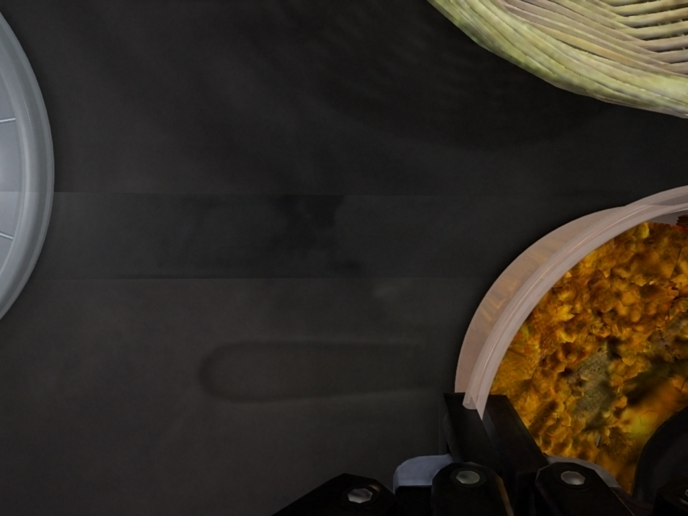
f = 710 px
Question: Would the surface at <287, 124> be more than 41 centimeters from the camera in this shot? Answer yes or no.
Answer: no

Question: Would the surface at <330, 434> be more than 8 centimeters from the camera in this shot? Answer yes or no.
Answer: yes

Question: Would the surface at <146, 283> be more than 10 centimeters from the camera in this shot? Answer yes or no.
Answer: yes

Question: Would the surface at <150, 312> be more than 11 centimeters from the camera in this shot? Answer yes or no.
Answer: yes

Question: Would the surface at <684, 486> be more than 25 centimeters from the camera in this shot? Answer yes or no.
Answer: no

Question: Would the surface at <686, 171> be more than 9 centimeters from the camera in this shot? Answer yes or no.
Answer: yes

